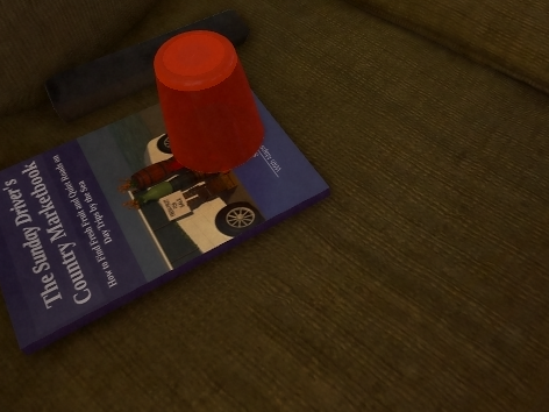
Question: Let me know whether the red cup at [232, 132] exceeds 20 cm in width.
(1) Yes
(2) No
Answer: (2)

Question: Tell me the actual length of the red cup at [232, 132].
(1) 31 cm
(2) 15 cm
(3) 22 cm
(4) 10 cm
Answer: (4)

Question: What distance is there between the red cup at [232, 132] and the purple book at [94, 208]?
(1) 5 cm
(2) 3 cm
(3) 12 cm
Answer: (3)

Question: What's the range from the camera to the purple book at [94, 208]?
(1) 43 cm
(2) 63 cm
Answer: (1)

